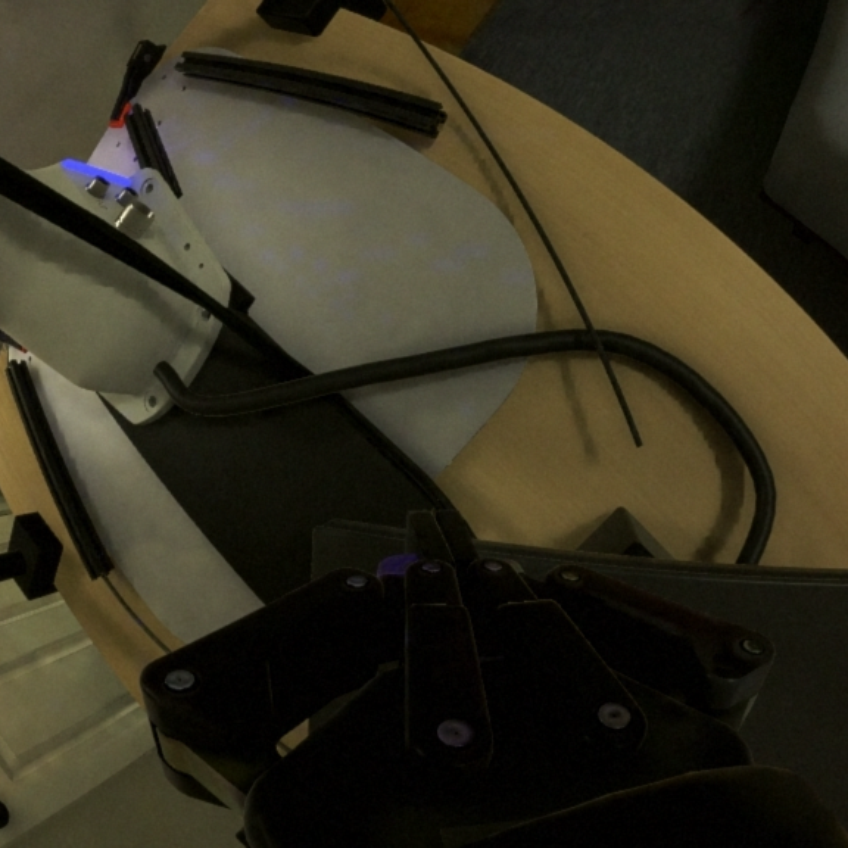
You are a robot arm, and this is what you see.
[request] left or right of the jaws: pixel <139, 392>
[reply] It's left for pixel <139, 392>.
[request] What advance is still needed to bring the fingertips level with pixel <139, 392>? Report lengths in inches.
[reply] Around 8.6in to go.
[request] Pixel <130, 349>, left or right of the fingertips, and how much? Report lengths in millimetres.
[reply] It comes to 174mm left.
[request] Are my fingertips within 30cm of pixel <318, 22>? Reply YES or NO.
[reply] NO
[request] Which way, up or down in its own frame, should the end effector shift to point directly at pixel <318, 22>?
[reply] Go up.
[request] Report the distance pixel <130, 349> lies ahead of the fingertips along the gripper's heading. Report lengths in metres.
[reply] 0.181m.
